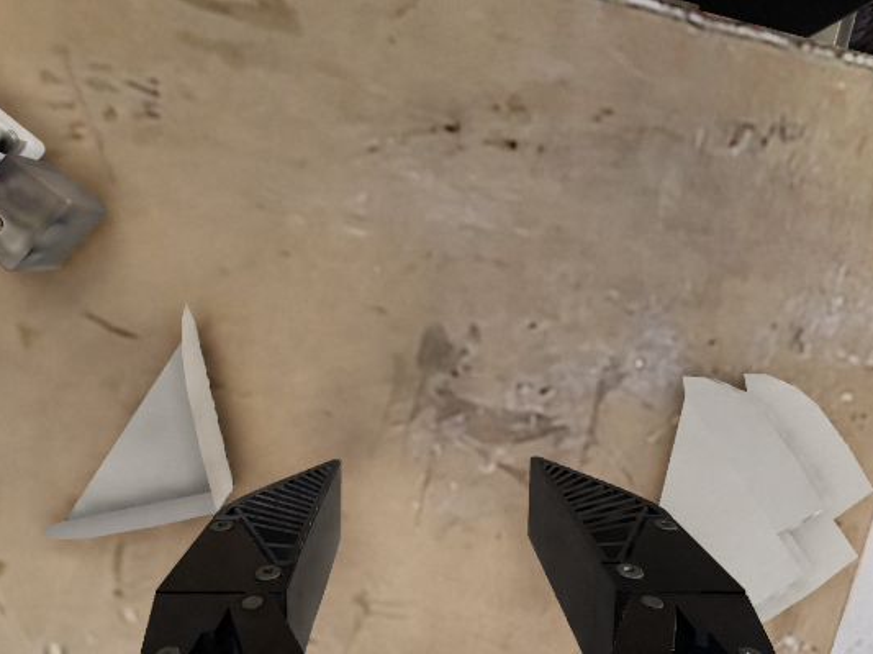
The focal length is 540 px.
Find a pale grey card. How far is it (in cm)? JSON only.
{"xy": [190, 474], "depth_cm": 19.6}
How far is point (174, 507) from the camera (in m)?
0.189
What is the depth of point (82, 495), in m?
0.195
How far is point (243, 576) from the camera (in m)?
0.105
